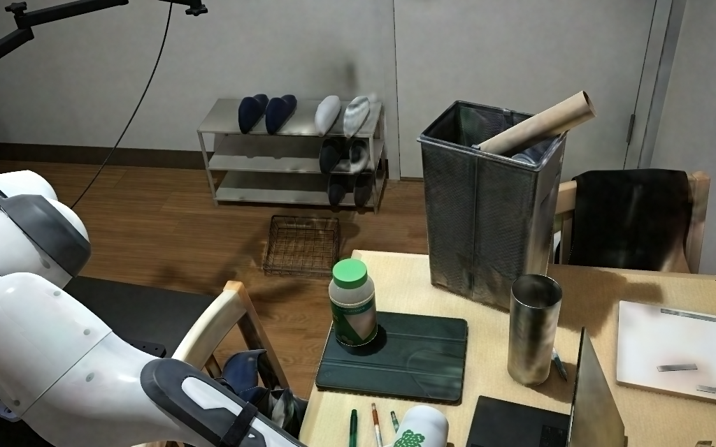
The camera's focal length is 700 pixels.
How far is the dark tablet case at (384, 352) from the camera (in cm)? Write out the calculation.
Actual size ≈ 25.2 cm
Endpoints: (325, 346), (463, 362)
Size in pixels = √((463 − 325)² + (362 − 346)²) = 139 px
Distance from the camera = focal length × actual size ÷ size in pixels = 700 × 25.2 ÷ 139 = 126.9 cm
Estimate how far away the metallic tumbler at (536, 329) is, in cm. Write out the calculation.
Actual size ≈ 7.5 cm
Endpoints: (509, 328), (555, 330)
Size in pixels = √((555 − 509)² + (330 − 328)²) = 46 px
Distance from the camera = focal length × actual size ÷ size in pixels = 700 × 7.5 ÷ 46 = 114.1 cm
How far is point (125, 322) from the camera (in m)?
1.372
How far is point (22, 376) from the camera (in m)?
0.614
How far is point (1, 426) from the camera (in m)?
1.147
